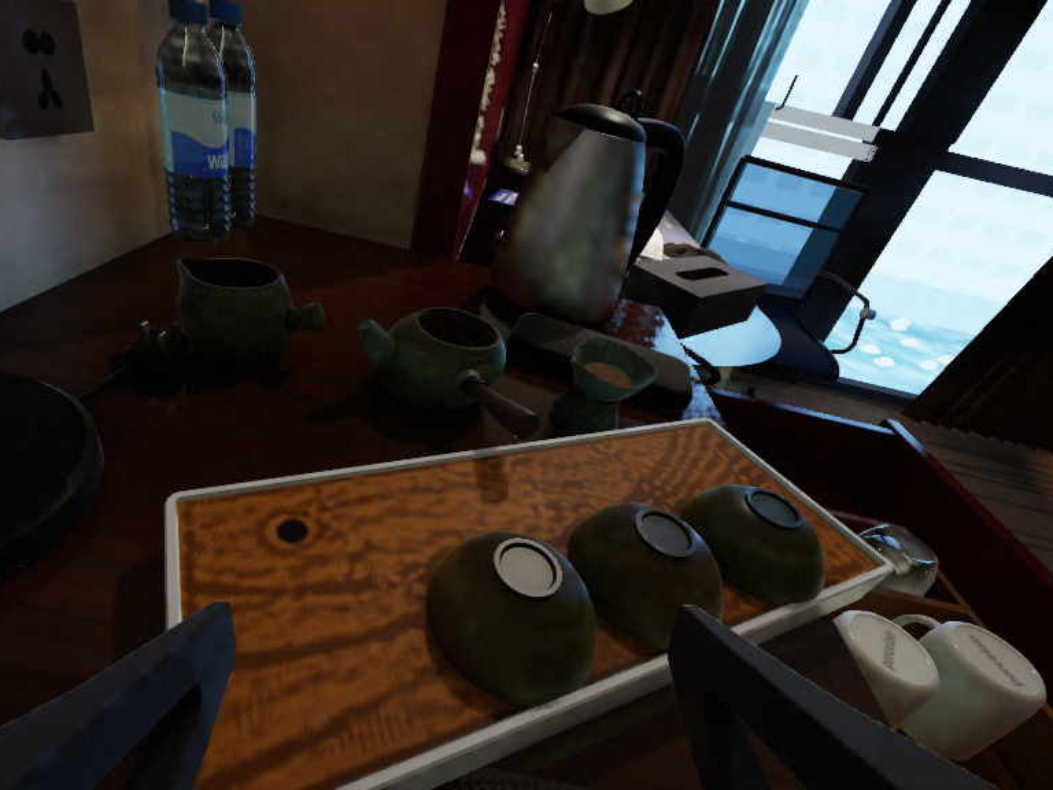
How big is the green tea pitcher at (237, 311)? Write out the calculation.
Actual span ≈ 10.2 cm
Endpoints: (178, 311), (323, 311)
Apparent span = 323 - 178 = 145 px
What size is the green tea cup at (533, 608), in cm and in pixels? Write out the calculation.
Actual span ≈ 6.7 cm
Endpoints: (443, 654), (583, 584)
Apparent span = √((583 - 443)² + (654 - 584)²) = 157 px
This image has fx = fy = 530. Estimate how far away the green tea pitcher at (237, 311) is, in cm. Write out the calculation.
Depth = focal length · actual span / apparent span = 530 · 10.2 / 145 = 37.3 cm
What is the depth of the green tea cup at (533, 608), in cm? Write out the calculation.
Depth = focal length · actual span / apparent span = 530 · 6.7 / 157 = 22.6 cm
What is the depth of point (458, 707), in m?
0.203
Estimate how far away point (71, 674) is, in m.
0.213
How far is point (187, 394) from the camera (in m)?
0.372
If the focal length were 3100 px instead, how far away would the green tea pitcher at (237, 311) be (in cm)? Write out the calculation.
Depth = focal length · actual span / apparent span = 3100 · 10.2 / 145 = 218.1 cm
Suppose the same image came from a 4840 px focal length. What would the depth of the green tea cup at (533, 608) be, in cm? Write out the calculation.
Depth = focal length · actual span / apparent span = 4840 · 6.7 / 157 = 206.5 cm
